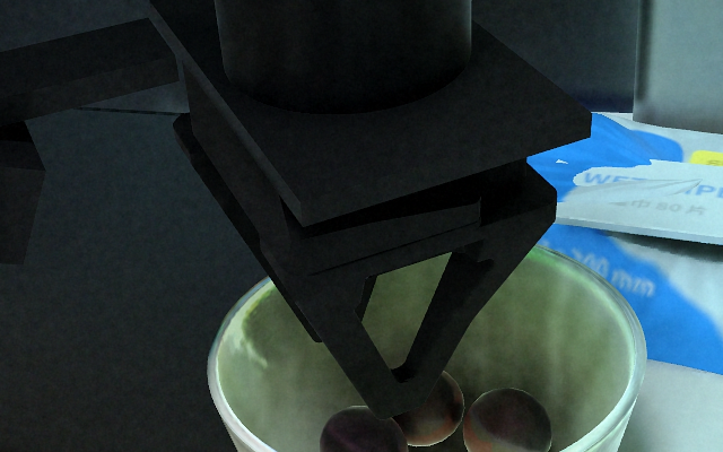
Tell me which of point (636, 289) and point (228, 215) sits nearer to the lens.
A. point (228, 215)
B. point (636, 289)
A

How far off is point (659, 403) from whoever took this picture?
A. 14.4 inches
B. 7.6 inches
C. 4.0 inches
A

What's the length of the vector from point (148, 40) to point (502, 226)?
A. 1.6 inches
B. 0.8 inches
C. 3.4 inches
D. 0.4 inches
C

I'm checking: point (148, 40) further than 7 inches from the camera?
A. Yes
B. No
A

